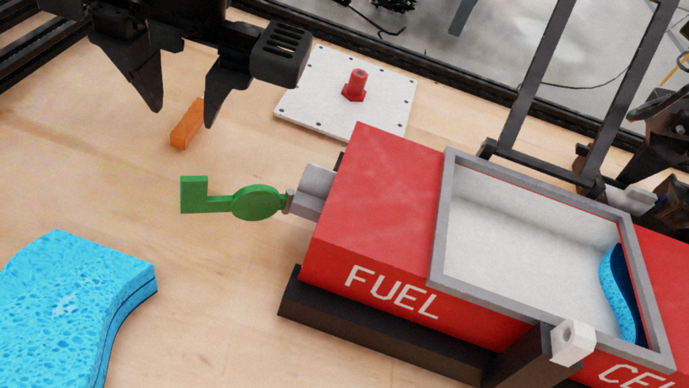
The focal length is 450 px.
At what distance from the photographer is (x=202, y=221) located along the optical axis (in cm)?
34.3

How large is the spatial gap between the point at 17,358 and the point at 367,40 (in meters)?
0.48

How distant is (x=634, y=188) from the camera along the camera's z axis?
465 millimetres

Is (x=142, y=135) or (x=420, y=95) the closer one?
(x=142, y=135)

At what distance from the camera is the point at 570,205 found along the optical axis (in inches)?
13.95

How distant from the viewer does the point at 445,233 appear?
288 mm

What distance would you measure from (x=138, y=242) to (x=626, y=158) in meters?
0.57

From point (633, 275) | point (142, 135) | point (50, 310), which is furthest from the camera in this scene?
point (142, 135)

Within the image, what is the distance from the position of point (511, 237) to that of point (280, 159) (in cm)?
21.1

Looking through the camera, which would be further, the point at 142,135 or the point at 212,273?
the point at 142,135

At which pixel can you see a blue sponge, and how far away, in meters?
[151,287], 0.287 meters

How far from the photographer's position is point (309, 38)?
1.073 ft

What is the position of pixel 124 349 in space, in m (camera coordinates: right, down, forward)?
(-0.132, 0.094, 0.268)

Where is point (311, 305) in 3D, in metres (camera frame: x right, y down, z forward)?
(-0.021, 0.072, 0.290)

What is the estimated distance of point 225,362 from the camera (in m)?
0.28

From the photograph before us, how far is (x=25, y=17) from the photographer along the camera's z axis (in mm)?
446

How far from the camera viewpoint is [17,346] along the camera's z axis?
223 millimetres

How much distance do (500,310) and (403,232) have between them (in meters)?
0.07

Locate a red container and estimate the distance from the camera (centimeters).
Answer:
(477, 311), 27.7 centimeters
